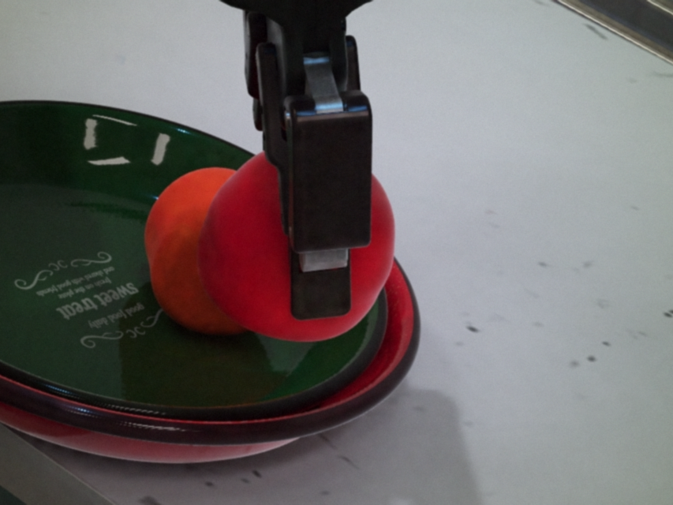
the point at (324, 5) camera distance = 85.0 centimetres
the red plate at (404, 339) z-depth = 103.0 centimetres
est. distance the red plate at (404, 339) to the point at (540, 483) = 8.2 centimetres
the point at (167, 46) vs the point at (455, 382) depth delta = 21.7 centimetres
